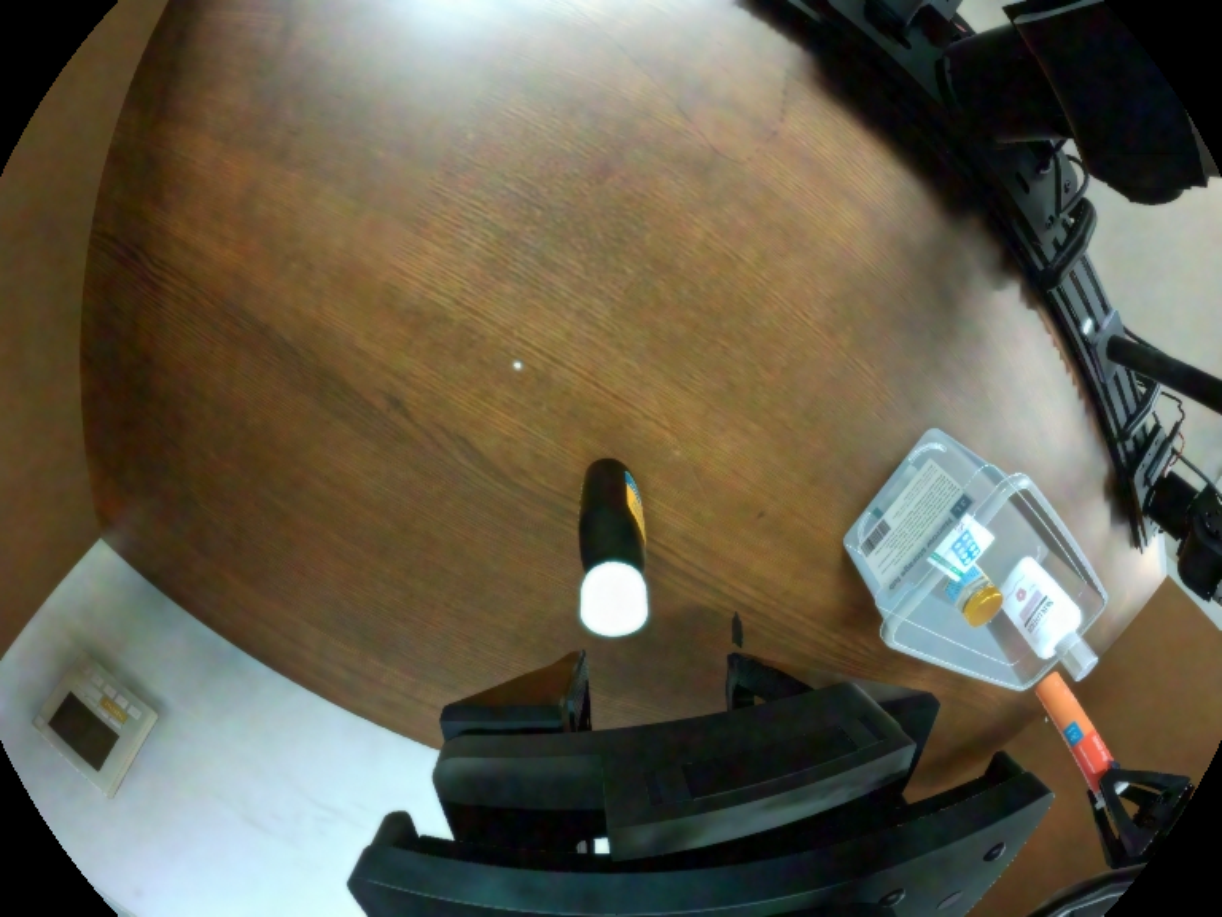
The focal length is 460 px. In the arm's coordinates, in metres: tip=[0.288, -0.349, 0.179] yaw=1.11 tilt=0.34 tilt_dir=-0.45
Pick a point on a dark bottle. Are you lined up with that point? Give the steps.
Dark bottle: at (603, 499)
Where the gripper would land: (634, 447)
Error right in the image ~ -0.018 m
Error up in the image ~ -0.004 m
Image right, in the arm's axes = (cos(yaw), sin(yaw)) = (cos(1.11), sin(1.11)) = (0.445, 0.896)
Image up, in the arm's axes = (-sin(yaw), cos(yaw)) = (-0.896, 0.445)
Move = error right * image right + error up * image up = -0.018 * (0.445, 0.896) + (-0.004) * (-0.896, 0.445) = (-0.004, -0.018) m
New position = tip + move = (0.288, -0.349) + (-0.004, -0.018) = (0.284, -0.367) m
Length of the move = sqrt((-0.004)**2 + (-0.018)**2) = 0.018 m
Lined up (within 0.02 m)? 0.018 < 0.02, so yes
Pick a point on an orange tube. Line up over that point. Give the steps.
Orange tube: at (1058, 693)
Where the gripper would land: (634, 447)
Error right in the image ~ 0.362 m
Error up in the image ~ -0.155 m
Image right, in the arm's axes = (cos(yaw), sin(yaw)) = (cos(1.11), sin(1.11)) = (0.445, 0.896)
Image up, in the arm's axes = (-sin(yaw), cos(yaw)) = (-0.896, 0.445)
Move = error right * image right + error up * image up = 0.362 * (0.445, 0.896) + (-0.155) * (-0.896, 0.445) = (0.300, 0.255) m
New position = tip + move = (0.288, -0.349) + (0.300, 0.255) = (0.588, -0.094) m
Length of the move = sqrt(0.300**2 + 0.255**2) = 0.394 m
Already lined up (within 0.02 m)? 0.394 >= 0.02, so no
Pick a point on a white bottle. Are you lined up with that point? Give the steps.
White bottle: at (1023, 605)
Where the gripper would land: (634, 447)
Error right in the image ~ 0.393 m
Error up in the image ~ -0.149 m
Image right, in the arm's axes = (cos(yaw), sin(yaw)) = (cos(1.11), sin(1.11)) = (0.445, 0.896)
Image up, in the arm's axes = (-sin(yaw), cos(yaw)) = (-0.896, 0.445)
Move = error right * image right + error up * image up = 0.393 * (0.445, 0.896) + (-0.149) * (-0.896, 0.445) = (0.308, 0.286) m
New position = tip + move = (0.288, -0.349) + (0.308, 0.286) = (0.596, -0.063) m
Length of the move = sqrt(0.308**2 + 0.286**2) = 0.420 m
Lined up (within 0.02 m)? 0.420 >= 0.02, so no
